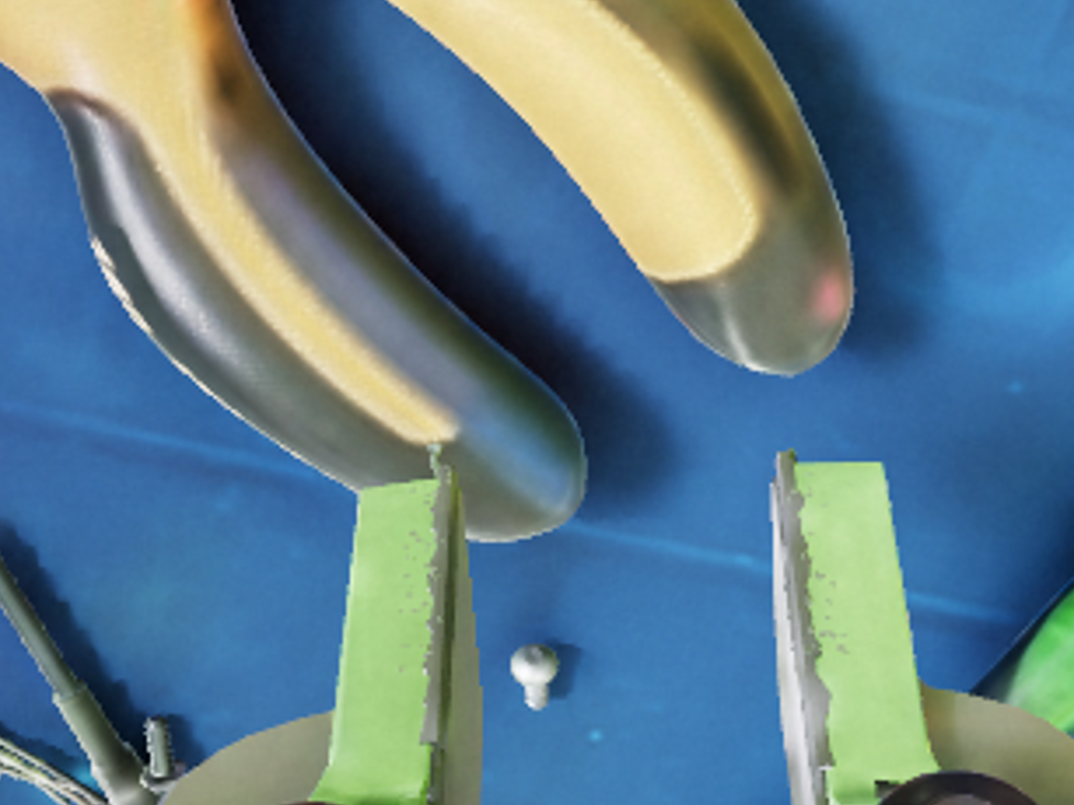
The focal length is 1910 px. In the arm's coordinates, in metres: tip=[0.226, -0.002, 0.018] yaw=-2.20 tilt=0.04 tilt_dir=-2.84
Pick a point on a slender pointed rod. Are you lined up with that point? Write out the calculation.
Slender pointed rod: at (89, 726)
Spot straight below the gripper: (602, 244)
Offset right in the picture ≈ -0.065 m
Offset up in the picture ≈ -0.060 m
Picture right, in the arm's axes = (cos(yaw), sin(yaw)) = (cos(-2.20), sin(-2.20)) = (-0.589, -0.808)
Picture up, in the arm's axes = (-sin(yaw), cos(yaw)) = (0.808, -0.589)
Move = offset right × picture right + offset up × picture up = -0.065 × (-0.589, -0.808) + (-0.060) × (0.808, -0.589) = (-0.010, 0.088) m
Goal = tip + move = (0.226, -0.002) + (-0.010, 0.088) = (0.216, 0.086) m
Distance to move = √((-0.010)² + 0.088²) = 0.089 m
Lined up (within 0.02 m)? 0.089 ≥ 0.02, so no
